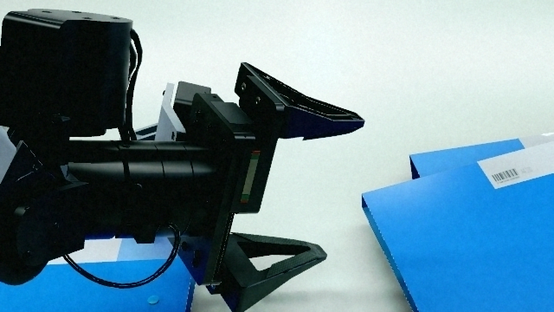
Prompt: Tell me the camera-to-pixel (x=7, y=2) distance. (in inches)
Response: approx. 44.2in

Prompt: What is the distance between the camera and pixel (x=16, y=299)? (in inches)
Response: approx. 25.6in

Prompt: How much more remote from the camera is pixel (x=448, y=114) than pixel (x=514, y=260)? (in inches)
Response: approx. 8.4in

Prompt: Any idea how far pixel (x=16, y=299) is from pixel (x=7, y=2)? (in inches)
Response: approx. 22.2in

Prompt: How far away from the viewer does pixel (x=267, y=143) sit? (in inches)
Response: approx. 21.7in

